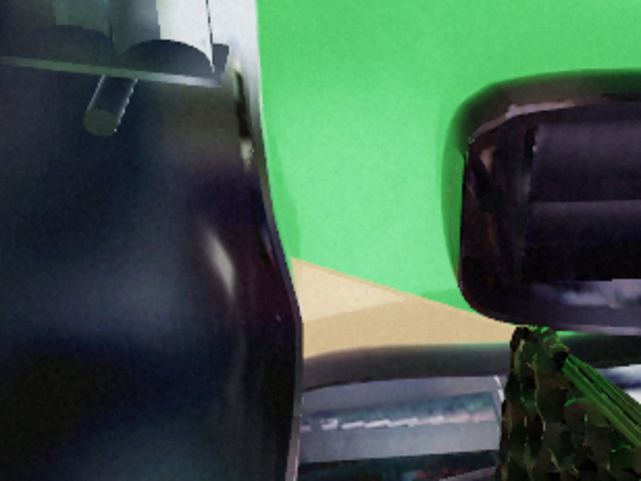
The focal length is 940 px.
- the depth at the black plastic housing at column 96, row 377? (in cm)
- 17.3 cm
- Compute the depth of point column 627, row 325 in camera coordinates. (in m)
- 0.178 m
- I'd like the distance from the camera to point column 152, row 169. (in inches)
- 6.5 in
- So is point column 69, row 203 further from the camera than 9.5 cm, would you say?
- yes
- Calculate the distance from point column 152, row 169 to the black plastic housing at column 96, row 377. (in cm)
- 4.0 cm
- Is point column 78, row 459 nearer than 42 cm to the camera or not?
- yes
